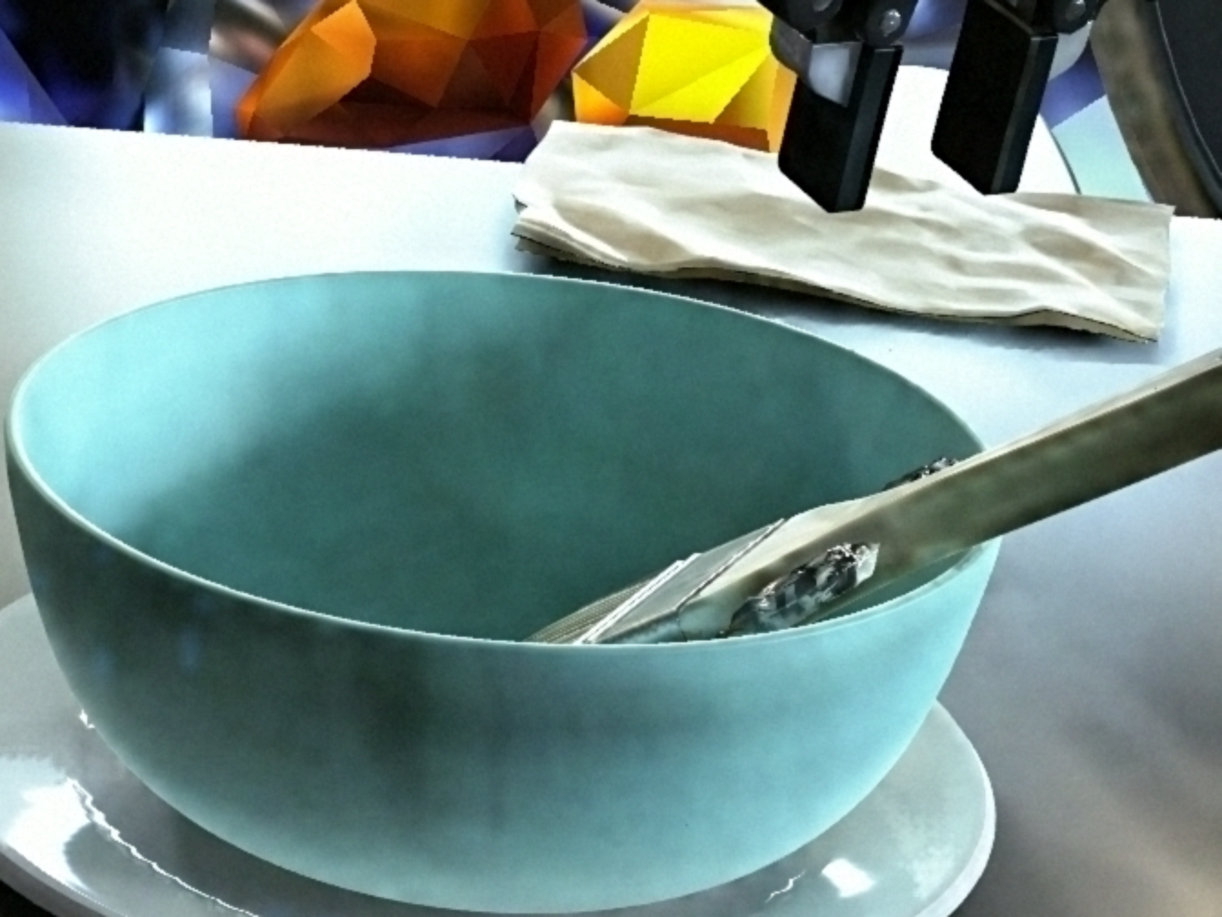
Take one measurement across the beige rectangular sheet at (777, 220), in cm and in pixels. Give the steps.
Real size ≈ 16.5 cm
Edges: (516, 181), (1169, 279)
Apparent size = sqrt((1169 - 516)^2 + (279 - 181)^2) = 660 px
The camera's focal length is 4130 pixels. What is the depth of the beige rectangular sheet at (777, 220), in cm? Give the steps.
Depth = focal length * real size / apparent size = 4130 * 16.5 / 660 = 103.2 cm
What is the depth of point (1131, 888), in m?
0.729
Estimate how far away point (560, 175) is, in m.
1.049
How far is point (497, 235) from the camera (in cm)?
101.9
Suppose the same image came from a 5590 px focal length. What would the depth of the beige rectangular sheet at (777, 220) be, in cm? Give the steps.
Depth = focal length * real size / apparent size = 5590 * 16.5 / 660 = 139.8 cm
